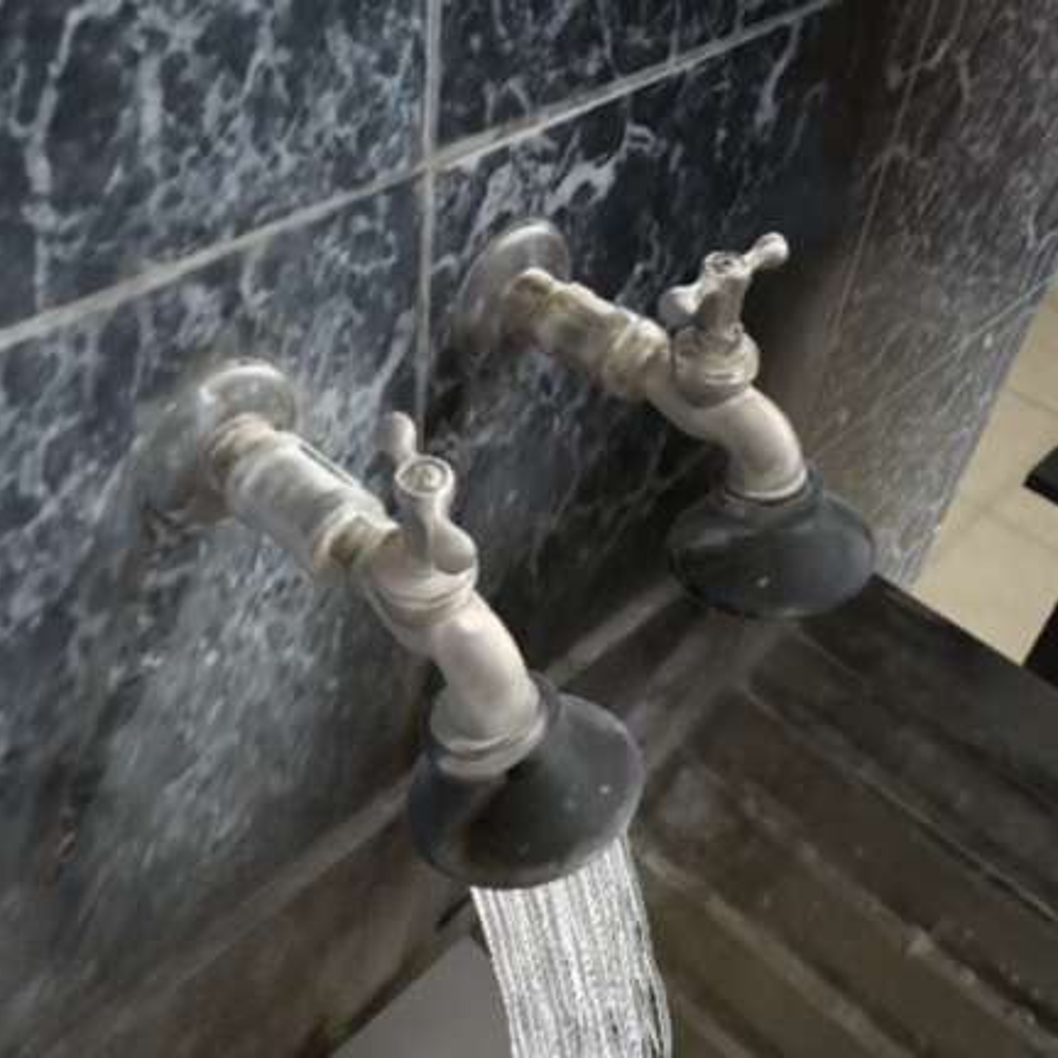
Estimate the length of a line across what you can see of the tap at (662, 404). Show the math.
Real size ≈ 18.3 cm
Opposite edges: (501, 233), (845, 599)
Size in the image = √((845 − 501)² + (599 − 233)²) = 502 px
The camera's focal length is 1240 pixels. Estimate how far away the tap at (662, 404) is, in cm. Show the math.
Distance from the camera = focal length × real size / size in the image = 1240 × 18.3 / 502 = 45.2 cm
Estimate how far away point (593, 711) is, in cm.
38.9
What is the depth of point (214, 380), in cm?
39.2
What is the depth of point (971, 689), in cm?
74.5
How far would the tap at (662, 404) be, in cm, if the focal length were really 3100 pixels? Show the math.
Distance from the camera = focal length × real size / size in the image = 3100 × 18.3 / 502 = 113.0 cm
